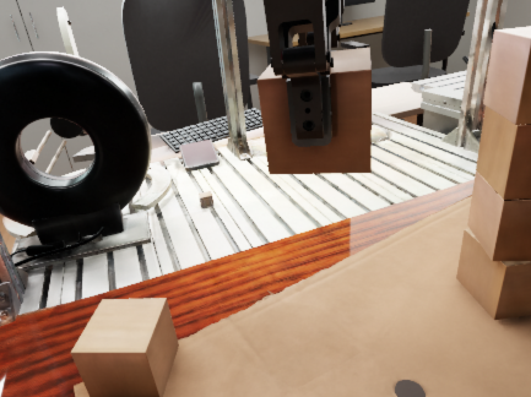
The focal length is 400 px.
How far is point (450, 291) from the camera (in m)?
0.40
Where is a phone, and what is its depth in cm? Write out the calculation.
Pixel: (201, 157)
Edge pixels: (182, 159), (215, 151)
Size in the image = sqrt((215 - 182)^2 + (159 - 151)^2) = 34 px
Real size ≈ 7.0 cm
Distance from the camera = focal length * real size / size in the image = 400 * 7.0 / 34 = 82.4 cm
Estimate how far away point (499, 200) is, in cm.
31.8
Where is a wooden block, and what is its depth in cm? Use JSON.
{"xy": [515, 240], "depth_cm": 32.5}
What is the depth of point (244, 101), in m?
1.68
